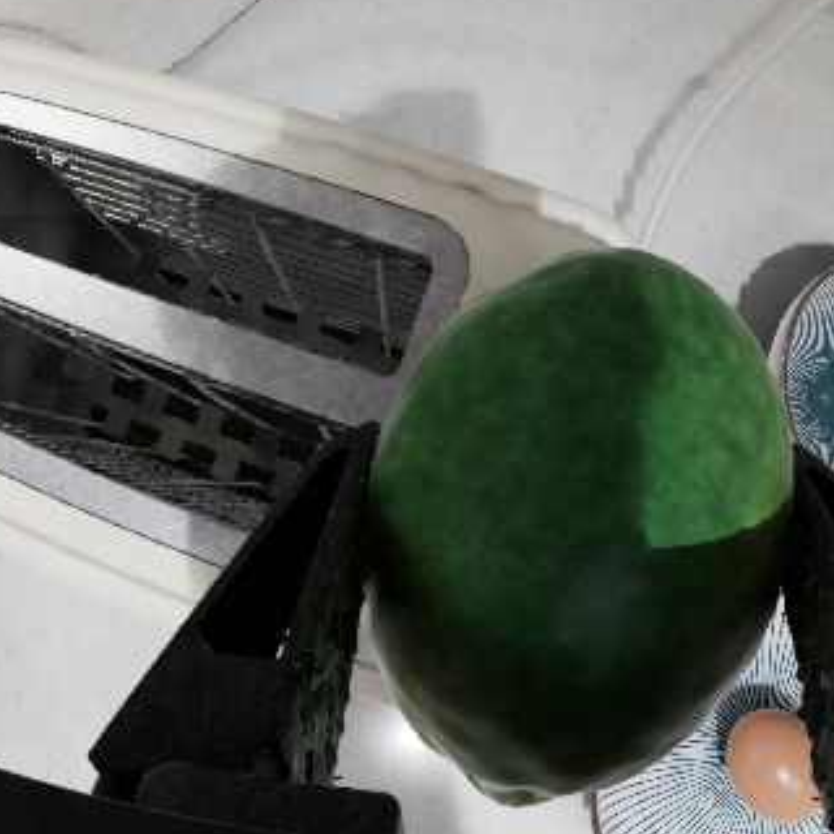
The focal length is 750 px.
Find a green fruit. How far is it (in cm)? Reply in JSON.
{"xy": [585, 441], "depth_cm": 8.3}
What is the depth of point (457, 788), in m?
0.297
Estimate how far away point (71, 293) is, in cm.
15.6
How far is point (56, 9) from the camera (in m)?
0.327
